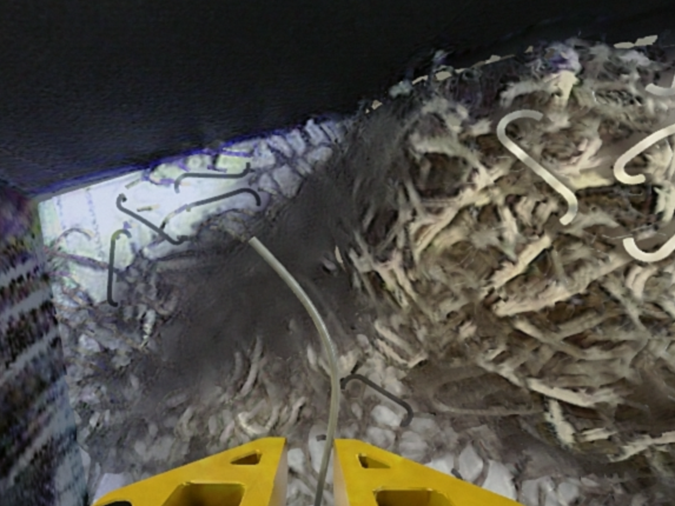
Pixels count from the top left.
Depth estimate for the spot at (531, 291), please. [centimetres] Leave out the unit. 9.9
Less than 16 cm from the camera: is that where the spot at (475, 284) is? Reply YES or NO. YES
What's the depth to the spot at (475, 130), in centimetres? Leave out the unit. 10.8
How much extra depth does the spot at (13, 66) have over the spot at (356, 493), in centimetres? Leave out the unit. 2.8
